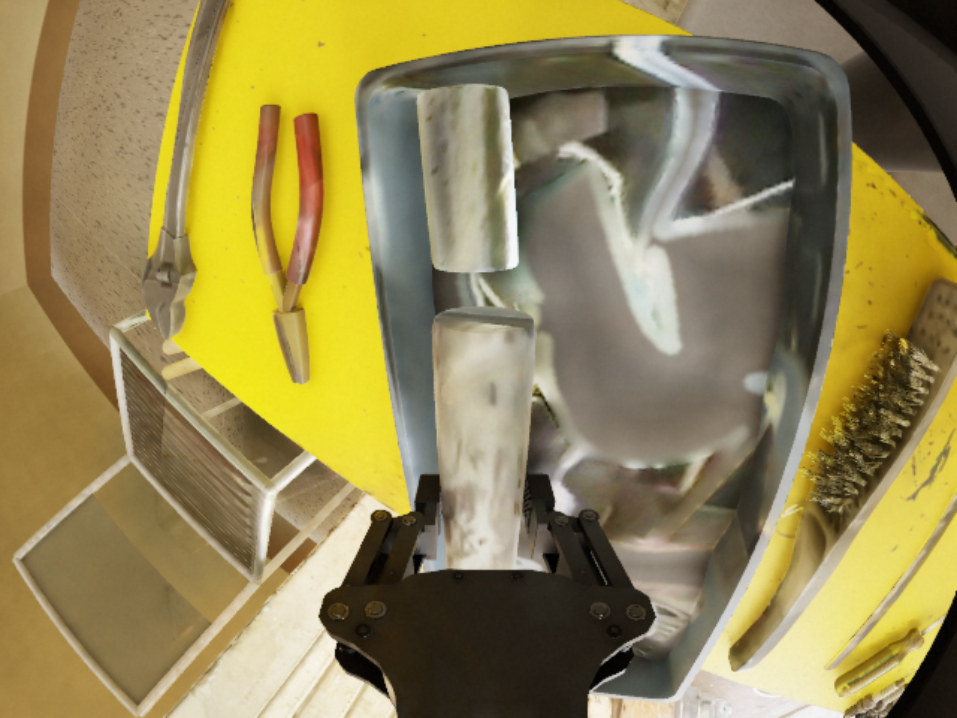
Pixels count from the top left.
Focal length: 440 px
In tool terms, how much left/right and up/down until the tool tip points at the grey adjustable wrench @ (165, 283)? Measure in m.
Left: 0.275 metres and up: 0.051 metres.

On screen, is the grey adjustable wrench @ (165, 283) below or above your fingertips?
Above.

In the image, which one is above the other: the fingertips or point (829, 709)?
The fingertips.

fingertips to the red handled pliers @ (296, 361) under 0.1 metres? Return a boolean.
False

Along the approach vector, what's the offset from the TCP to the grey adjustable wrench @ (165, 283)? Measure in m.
0.182 metres.

